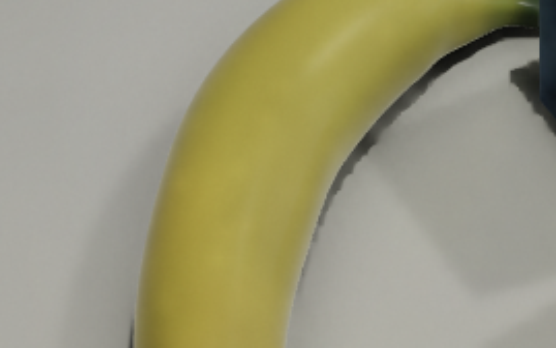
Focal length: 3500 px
Q1. Kindly provide the distance between the toy banana @ (319,83) and the point at (244,320). In inches, please. Just the number.
A1. 2.7

Q2. Camera-to-toy banana @ (319,83) range, in inches? Just the number.
A2. 31.5

Q3. Say the depth of the point at (482,179). In inches, please. Just the number.
A3. 32.4

Q4. What's the camera depth reading for the point at (236,106), in inches? Just the number.
A4. 31.1

Q5. Does the gap between the lens and the point at (232,295) exceed 60 in? (yes/no)
A5. No

